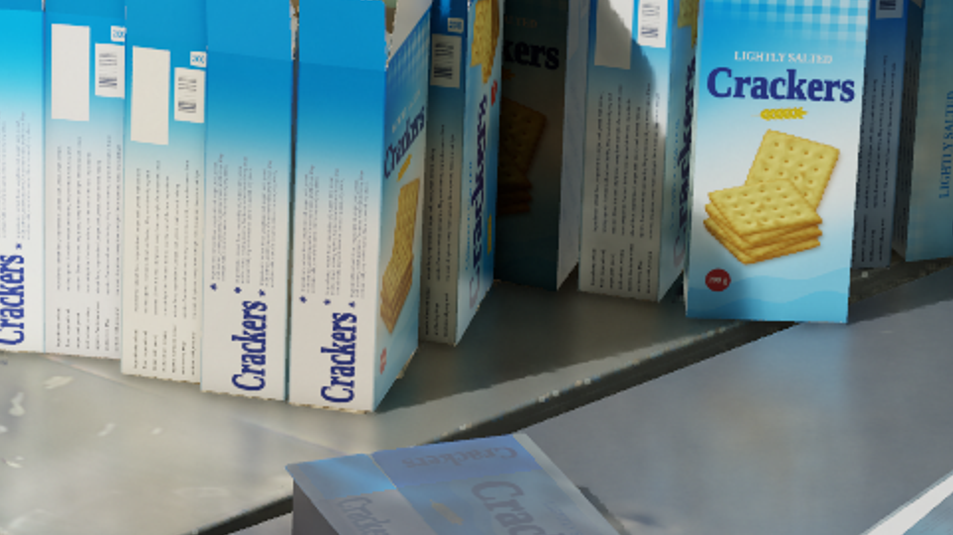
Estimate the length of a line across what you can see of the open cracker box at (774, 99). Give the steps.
Actual size ≈ 11.3 cm
Opposite edges: (693, 95), (861, 104)
Apparent size = √((861 − 693)² + (104 − 95)²) = 168 px
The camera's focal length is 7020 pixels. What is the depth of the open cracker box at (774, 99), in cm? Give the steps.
Distance = focal length × actual size ÷ apparent size = 7020 × 11.3 ÷ 168 = 472.2 cm
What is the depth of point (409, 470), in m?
4.454
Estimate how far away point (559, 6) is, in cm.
473.3
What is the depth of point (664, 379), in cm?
471.6
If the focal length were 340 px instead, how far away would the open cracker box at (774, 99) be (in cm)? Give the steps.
Distance = focal length × actual size ÷ apparent size = 340 × 11.3 ÷ 168 = 22.9 cm
